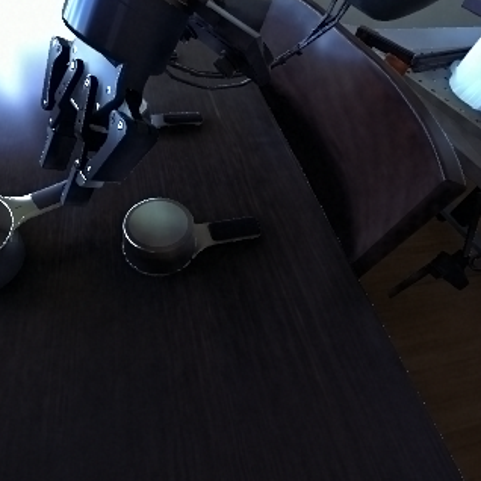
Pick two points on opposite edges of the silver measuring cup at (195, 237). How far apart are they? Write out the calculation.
Actual size ~ 12.6 cm
Edges: (122, 237), (249, 237)
Size in the image = 249 - 122 = 127 px
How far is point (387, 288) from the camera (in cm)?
127.0
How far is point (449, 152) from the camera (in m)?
0.306
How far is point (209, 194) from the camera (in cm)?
39.3
